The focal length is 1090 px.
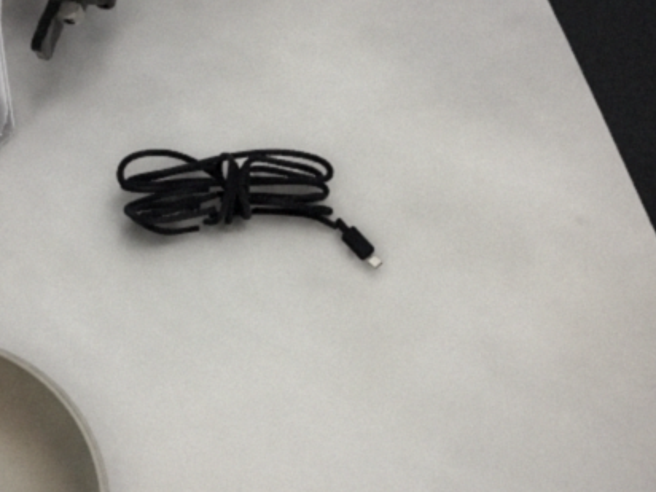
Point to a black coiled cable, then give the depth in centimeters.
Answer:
(233, 183), 66.0 centimeters

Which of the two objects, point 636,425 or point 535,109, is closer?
point 636,425

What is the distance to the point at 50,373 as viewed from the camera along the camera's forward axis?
62.6 centimetres

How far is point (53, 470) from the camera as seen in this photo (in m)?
0.58

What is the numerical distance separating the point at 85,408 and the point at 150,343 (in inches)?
2.15

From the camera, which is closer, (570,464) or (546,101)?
(570,464)

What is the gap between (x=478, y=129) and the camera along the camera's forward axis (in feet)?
2.47

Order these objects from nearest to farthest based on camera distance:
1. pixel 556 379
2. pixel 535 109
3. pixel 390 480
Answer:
pixel 390 480, pixel 556 379, pixel 535 109

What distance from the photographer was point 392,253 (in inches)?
27.19

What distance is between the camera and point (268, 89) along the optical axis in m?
0.76

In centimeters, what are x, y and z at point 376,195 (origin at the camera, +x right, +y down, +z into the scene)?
(3.1, -3.3, 71.5)

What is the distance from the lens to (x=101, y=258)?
0.67 m

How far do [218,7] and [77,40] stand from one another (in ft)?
0.35

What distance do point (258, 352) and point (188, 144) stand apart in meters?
0.16

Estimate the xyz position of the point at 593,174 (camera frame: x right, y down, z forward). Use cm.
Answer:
(17.6, -4.8, 73.8)

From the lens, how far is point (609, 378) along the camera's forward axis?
2.148 feet

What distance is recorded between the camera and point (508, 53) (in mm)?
794

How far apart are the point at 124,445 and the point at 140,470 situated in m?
0.02
